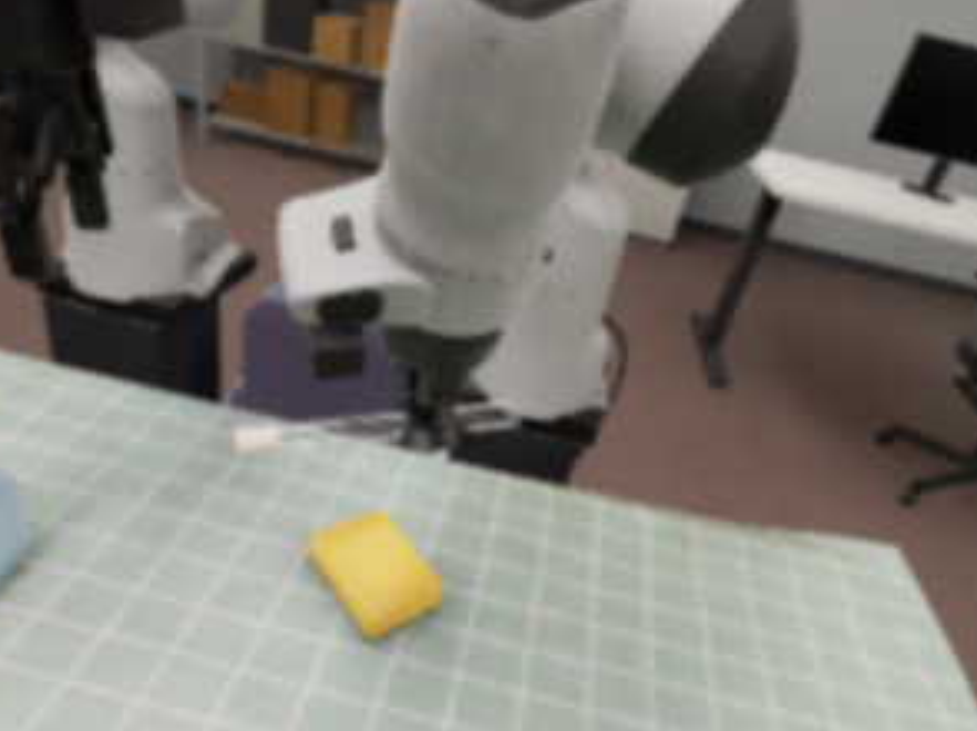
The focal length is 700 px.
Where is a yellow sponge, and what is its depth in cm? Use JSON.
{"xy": [377, 606], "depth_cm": 49.4}
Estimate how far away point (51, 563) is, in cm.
50.5
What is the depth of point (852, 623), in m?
0.621
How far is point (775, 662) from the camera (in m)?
0.565
